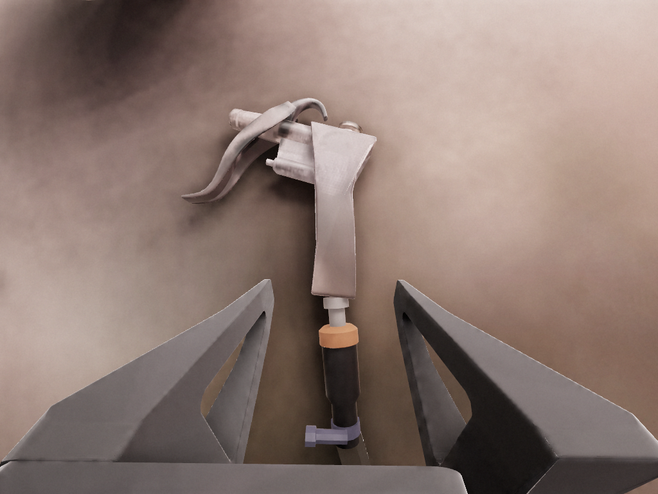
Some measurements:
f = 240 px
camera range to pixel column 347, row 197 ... 13.4 cm
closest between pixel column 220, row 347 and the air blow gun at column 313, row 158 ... pixel column 220, row 347
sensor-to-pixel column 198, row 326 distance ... 7.0 cm
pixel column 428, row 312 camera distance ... 7.9 cm
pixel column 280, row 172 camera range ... 14.3 cm
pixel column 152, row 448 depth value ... 4.3 cm
